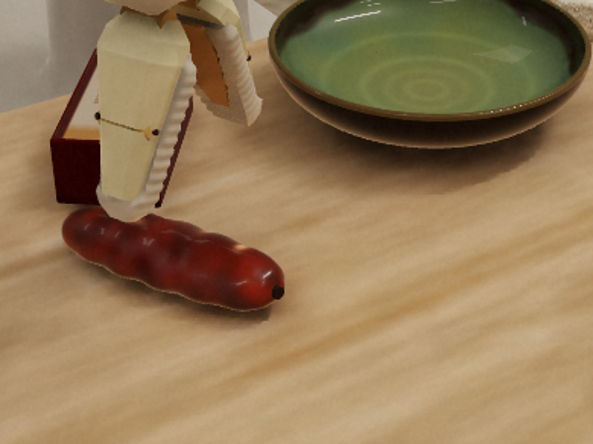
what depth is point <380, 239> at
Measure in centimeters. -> 76.7
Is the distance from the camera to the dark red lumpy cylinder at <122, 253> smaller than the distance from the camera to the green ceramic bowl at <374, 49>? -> Yep
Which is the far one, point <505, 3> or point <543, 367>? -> point <505, 3>
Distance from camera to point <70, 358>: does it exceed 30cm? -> Yep
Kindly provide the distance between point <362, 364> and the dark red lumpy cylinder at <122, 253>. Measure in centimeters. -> 14.0
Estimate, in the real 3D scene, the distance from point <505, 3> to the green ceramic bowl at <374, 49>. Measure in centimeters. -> 9.5
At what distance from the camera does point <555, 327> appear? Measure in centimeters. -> 69.9
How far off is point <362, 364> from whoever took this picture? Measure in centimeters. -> 67.6
